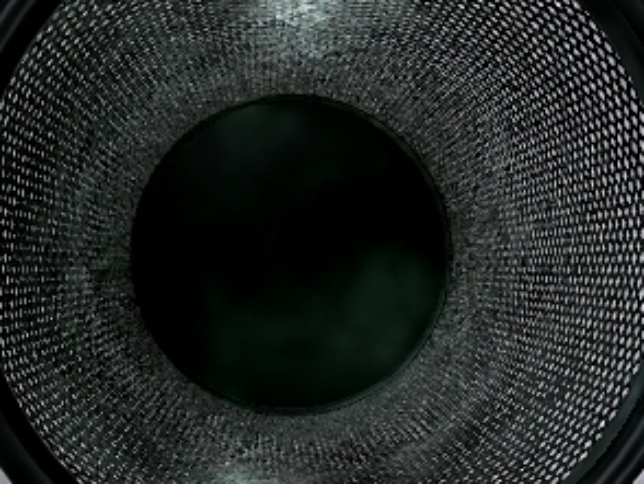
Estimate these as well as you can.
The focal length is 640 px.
Input: If I'm looking through this camera, how far away is the point at 237,434? Report lengths in centimetres. Return JSON.
Output: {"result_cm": 12.9}
Input: How far from the camera would you say the black mesh pen holder near 316,204 is? Report lengths in centimetres. Return JSON.
Output: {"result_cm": 15.9}
Input: whats closer to the camera the point at 191,88 or the point at 353,255
Return JSON.
Output: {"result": "point at 191,88"}
